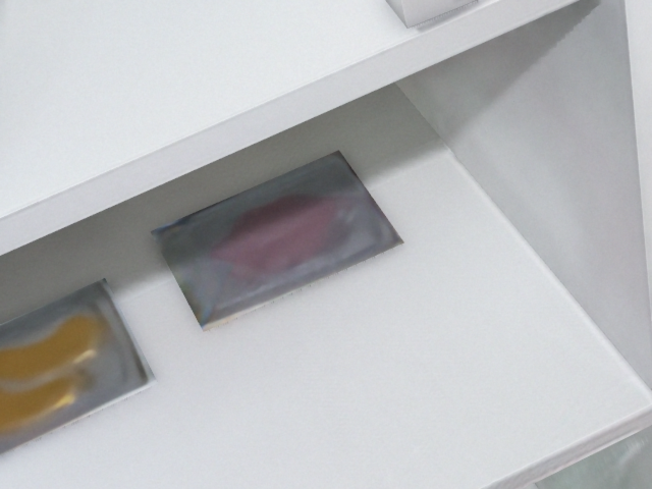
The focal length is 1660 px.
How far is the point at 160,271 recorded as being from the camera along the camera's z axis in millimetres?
860

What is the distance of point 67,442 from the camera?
789mm

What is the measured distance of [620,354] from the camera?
2.508ft

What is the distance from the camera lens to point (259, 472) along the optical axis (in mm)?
755

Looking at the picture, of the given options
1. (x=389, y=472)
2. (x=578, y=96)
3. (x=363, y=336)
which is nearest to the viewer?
(x=578, y=96)

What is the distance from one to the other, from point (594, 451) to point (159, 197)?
288mm

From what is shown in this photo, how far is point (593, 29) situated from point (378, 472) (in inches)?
9.04

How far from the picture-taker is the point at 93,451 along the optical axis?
30.79 inches

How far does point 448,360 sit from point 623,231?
126 mm

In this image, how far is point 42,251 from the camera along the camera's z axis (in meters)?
0.89

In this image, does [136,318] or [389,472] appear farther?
[136,318]

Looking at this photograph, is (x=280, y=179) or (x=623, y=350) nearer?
(x=623, y=350)

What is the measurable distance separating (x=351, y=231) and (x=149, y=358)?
0.12 m

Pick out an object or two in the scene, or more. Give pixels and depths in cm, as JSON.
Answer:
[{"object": "eye mask packet", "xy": [74, 347], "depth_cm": 82.6}]

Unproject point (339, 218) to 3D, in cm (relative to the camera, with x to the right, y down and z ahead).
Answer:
(0.7, -1.3, 85.6)

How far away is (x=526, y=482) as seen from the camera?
2.418ft

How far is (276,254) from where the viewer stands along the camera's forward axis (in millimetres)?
846

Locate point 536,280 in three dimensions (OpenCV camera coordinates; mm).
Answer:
(102, 18, 806)
